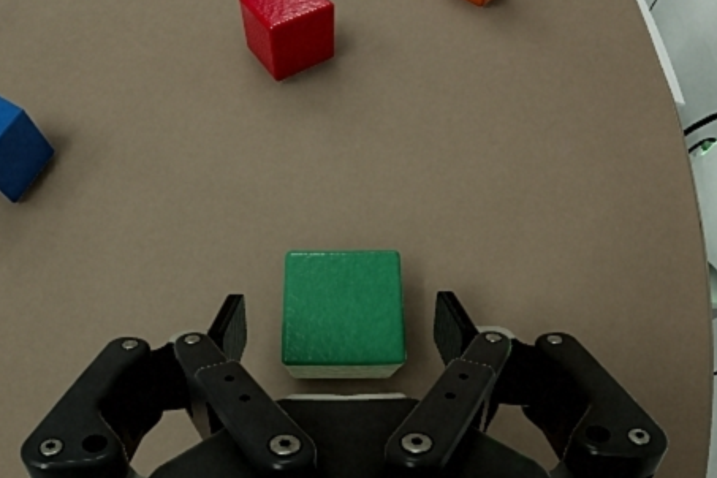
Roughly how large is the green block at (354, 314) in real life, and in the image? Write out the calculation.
Actual size ≈ 4.8 cm
Endpoints: (283, 314), (403, 314)
Size in the image = 403 - 283 = 120 px
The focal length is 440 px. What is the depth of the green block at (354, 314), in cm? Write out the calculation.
Depth = focal length · actual size / size in the image = 440 · 4.8 / 120 = 17.6 cm
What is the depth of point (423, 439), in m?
0.075
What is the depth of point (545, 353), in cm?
11.1
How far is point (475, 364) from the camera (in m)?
0.102
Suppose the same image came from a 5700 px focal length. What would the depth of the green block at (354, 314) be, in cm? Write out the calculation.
Depth = focal length · actual size / size in the image = 5700 · 4.8 / 120 = 228.0 cm
